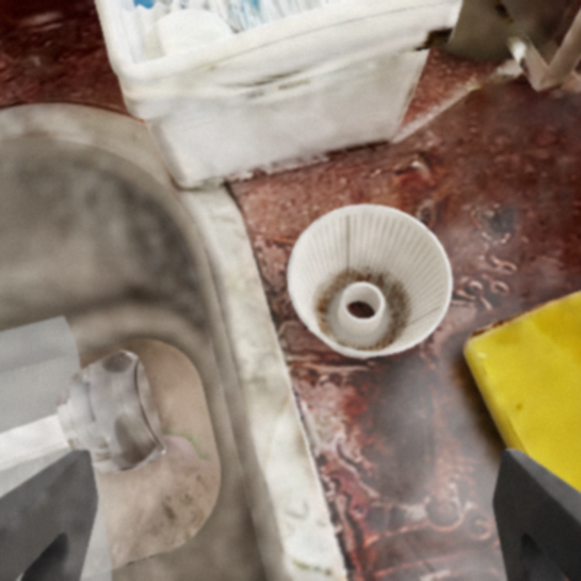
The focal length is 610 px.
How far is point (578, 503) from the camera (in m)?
0.088
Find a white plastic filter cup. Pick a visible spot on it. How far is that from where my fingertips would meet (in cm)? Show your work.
Where the fingertips would meet: at (294, 475), depth ≈ 11.6 cm
White plastic filter cup: at (353, 247), depth ≈ 25.7 cm
Ahead = object depth − fingertip depth = 25.7 − 11.6 = 14.1 cm
Right of the fingertips ≈ 2.3 cm
Down from the fingertips ≈ -5.4 cm
Distance = √(ahead² + right² + down²) = √(14.1² + 2.3² + (-5.4)²) = 15.3 cm
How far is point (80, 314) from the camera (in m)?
0.483
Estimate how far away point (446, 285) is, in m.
0.227
